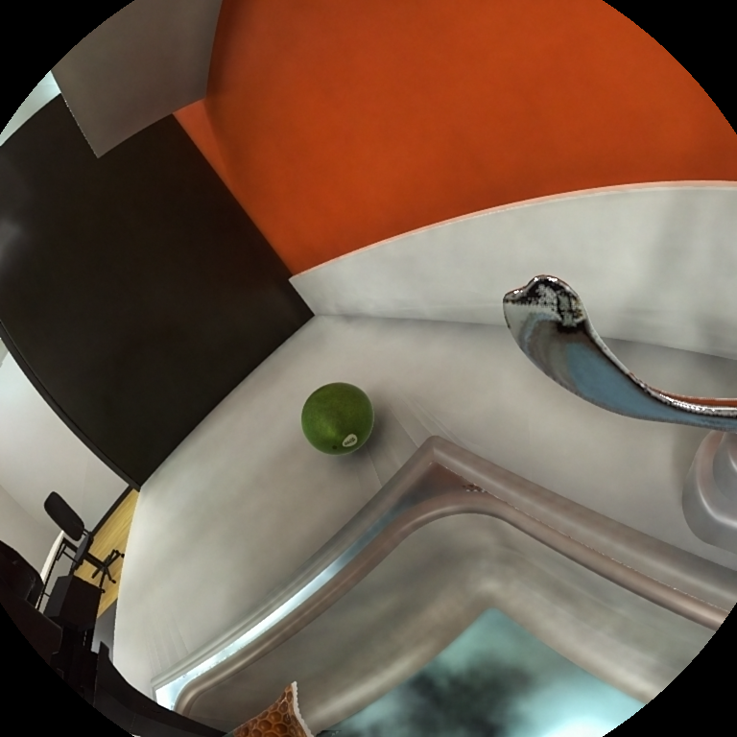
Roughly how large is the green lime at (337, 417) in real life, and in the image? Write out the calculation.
True span ~ 5.8 cm
Edge pixels: (337, 381), (337, 455)
Apparent span = 455 - 381 = 74 px
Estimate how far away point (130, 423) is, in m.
0.508
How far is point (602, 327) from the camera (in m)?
0.167
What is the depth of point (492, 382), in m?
0.211
